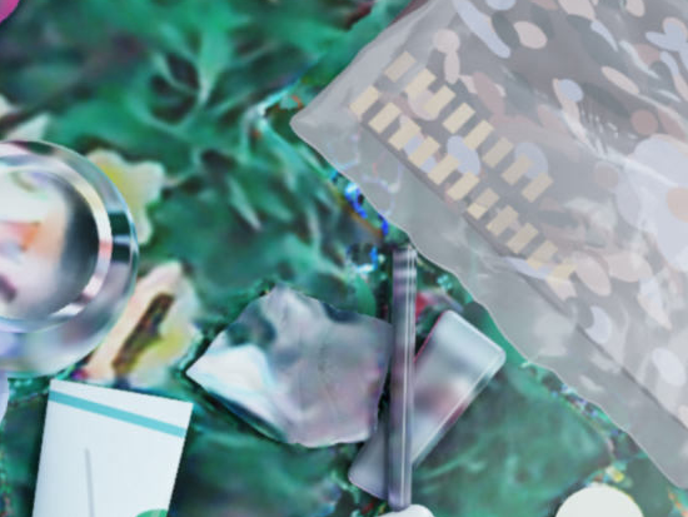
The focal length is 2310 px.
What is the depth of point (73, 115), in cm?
64.7
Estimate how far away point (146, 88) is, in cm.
64.9
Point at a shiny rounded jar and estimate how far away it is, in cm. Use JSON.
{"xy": [35, 297], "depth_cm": 57.8}
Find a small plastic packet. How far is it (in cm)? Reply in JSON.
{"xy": [312, 367], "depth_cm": 63.8}
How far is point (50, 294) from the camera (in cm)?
57.8
